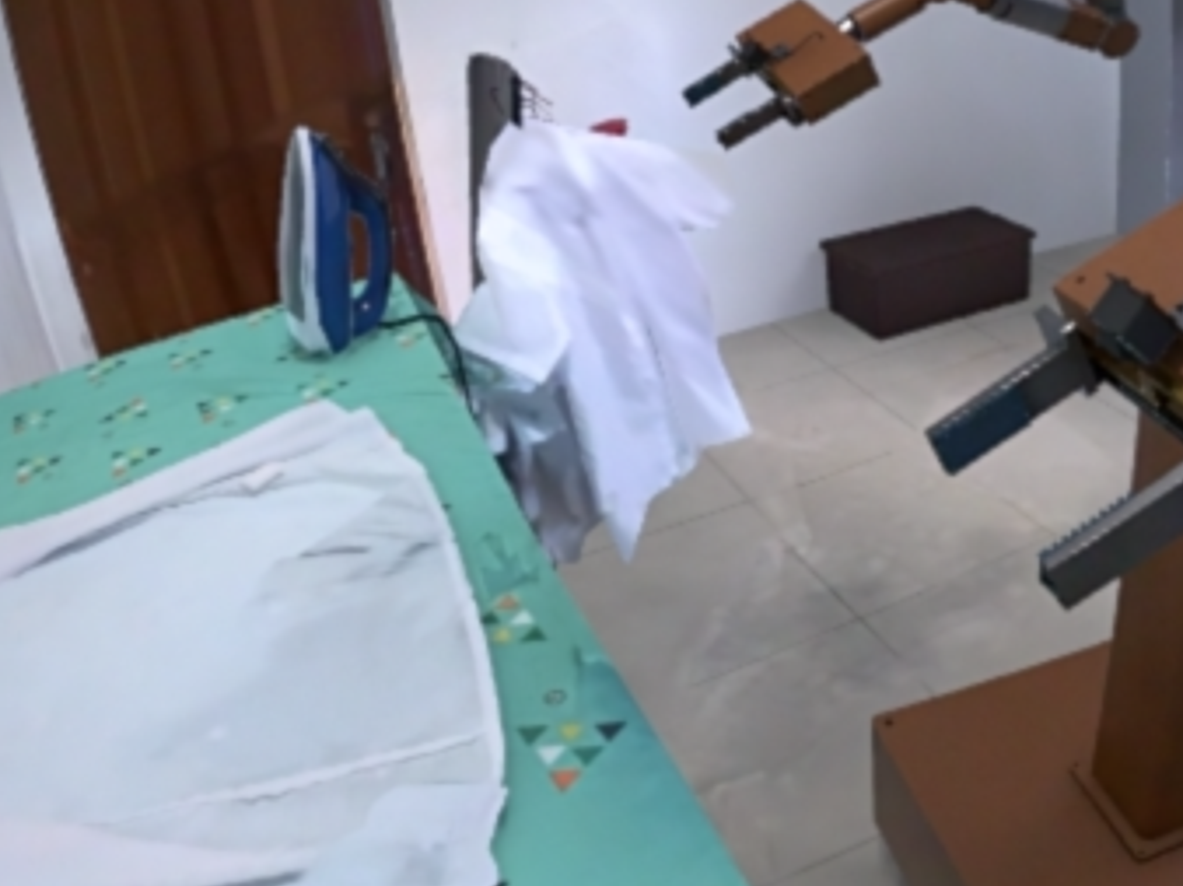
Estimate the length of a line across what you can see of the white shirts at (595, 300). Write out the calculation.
Physical size ≈ 58.9 cm
Opposite edges: (584, 129), (612, 538)
Size in the image = √((612 - 584)² + (538 - 129)²) = 410 px
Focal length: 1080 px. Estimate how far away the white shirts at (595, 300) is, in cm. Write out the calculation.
Distance = focal length × physical size / size in the image = 1080 × 58.9 / 410 = 155.2 cm
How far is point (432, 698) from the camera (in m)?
0.642
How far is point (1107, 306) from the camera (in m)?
0.378
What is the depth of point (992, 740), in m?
1.321
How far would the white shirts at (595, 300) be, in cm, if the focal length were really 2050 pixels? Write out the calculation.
Distance = focal length × physical size / size in the image = 2050 × 58.9 / 410 = 294.5 cm
